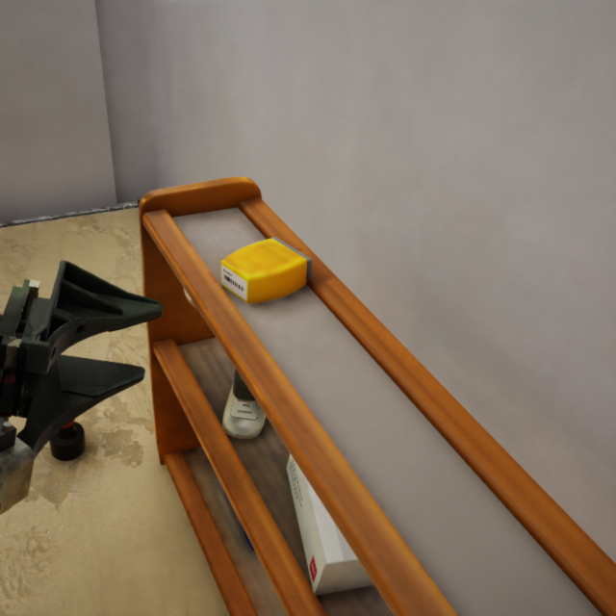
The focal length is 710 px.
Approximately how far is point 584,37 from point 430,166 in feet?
0.557

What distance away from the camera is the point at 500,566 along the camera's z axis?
321 millimetres

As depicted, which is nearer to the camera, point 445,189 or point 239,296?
point 239,296

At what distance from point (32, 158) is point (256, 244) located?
0.800 m

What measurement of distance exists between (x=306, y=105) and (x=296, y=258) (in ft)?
0.894

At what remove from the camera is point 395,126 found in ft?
1.900

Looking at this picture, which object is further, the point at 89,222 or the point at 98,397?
the point at 89,222

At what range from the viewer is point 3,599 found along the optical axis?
60.5 cm

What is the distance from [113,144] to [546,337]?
3.103ft

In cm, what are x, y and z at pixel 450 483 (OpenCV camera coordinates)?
(7.3, 9.0, 36.1)

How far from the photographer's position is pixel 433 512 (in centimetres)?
34.4

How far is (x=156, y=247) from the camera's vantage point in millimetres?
598

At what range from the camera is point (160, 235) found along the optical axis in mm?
546

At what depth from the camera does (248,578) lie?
61.8 cm

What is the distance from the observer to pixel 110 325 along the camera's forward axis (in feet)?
1.569

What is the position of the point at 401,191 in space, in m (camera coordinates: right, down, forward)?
(0.079, -0.098, 0.591)

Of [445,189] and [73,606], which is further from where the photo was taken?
[73,606]
